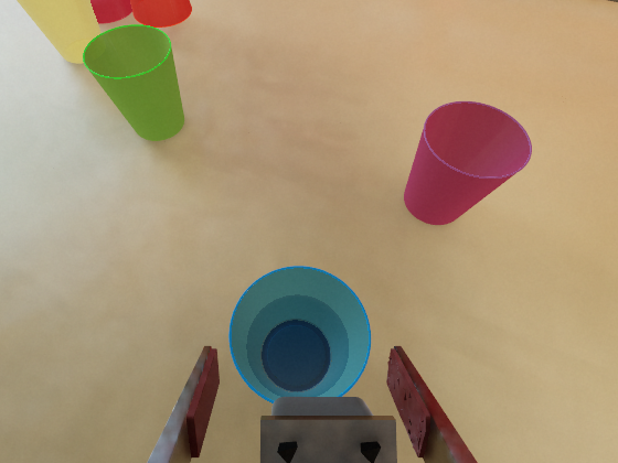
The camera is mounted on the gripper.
1. Estimate the real-world distance between the green plastic cup at [144, 89] and the magenta plastic cup at [455, 150]. (Unit: metres) Number only.
0.281
2. The green plastic cup at [144, 89] width in metres? Number only.
0.069
3. Which has the larger depth value, the green plastic cup at [144, 89] or the blue plastic cup at [290, 316]?
green plastic cup
4. depth of the yellow plastic cup at [61, 0]
(Unit: metres) Number only.
0.338
5. Quick one: depth of the magenta plastic cup at [455, 150] in metres? Number only.
0.288
